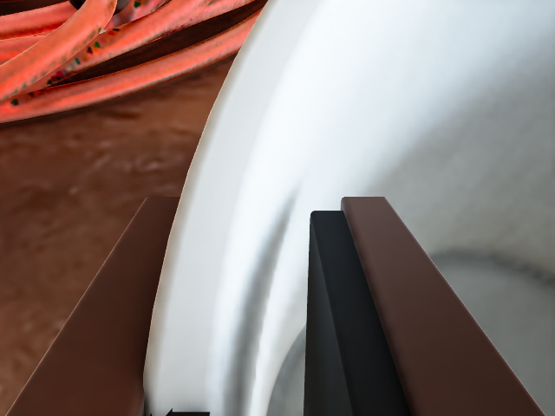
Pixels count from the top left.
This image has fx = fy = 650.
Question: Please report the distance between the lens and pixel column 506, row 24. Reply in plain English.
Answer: Pixel column 506, row 24 lies at roughly 8.7 cm from the camera.

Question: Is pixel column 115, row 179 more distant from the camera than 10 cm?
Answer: yes

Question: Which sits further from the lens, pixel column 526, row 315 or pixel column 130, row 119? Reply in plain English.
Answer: Between pixel column 130, row 119 and pixel column 526, row 315, the more distant from the lens is pixel column 130, row 119.

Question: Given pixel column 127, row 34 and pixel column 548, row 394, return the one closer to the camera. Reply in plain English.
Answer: From the camera's viewpoint, the closer of pixel column 127, row 34 and pixel column 548, row 394 is pixel column 548, row 394.

